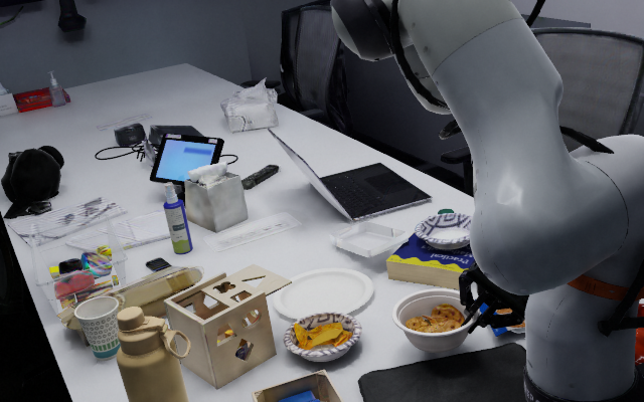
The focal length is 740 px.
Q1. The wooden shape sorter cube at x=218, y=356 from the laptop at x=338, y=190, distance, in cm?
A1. 90

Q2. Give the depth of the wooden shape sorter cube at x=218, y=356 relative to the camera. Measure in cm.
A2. 134

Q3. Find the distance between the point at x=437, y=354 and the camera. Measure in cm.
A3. 136

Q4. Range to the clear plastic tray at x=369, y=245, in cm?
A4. 174

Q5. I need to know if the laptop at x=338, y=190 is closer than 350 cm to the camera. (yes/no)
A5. yes

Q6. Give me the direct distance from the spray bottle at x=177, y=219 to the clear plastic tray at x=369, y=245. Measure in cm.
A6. 50

